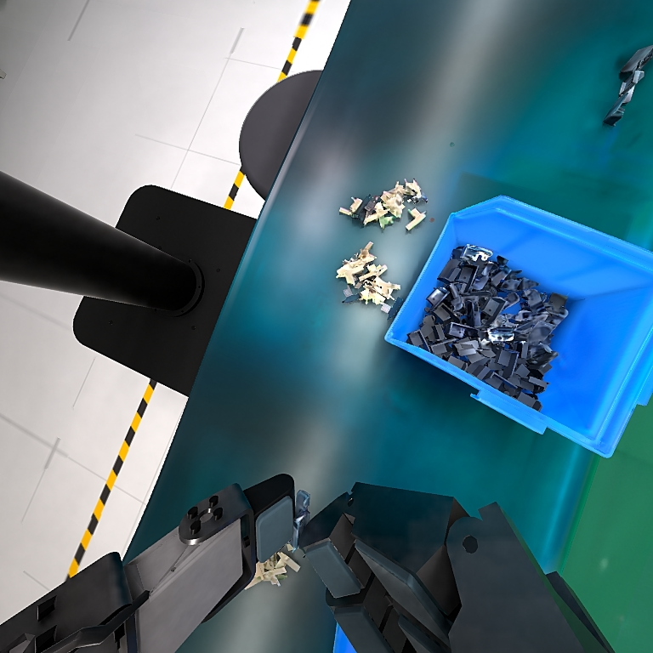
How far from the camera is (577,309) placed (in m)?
0.16

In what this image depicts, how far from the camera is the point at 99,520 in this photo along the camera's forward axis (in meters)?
0.98

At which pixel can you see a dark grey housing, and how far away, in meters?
[508, 358], 0.155 meters

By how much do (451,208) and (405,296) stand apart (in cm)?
10.0

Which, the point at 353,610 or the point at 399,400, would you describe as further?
the point at 399,400

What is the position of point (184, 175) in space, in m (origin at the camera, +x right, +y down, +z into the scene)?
(-0.804, -0.857, 1.107)

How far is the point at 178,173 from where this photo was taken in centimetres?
111.3

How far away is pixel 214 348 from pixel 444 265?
0.793 ft

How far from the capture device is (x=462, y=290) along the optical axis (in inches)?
6.54

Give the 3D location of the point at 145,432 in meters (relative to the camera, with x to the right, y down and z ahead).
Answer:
(-0.924, 0.541, 0.996)

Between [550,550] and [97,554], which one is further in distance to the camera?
[97,554]

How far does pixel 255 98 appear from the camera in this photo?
1100mm

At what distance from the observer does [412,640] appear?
0.07 m

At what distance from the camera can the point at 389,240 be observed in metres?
0.20

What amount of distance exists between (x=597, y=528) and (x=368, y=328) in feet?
0.87

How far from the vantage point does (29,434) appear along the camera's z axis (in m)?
1.07

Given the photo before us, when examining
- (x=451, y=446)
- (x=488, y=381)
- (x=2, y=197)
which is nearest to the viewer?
(x=488, y=381)

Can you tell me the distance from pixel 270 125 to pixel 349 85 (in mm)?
312
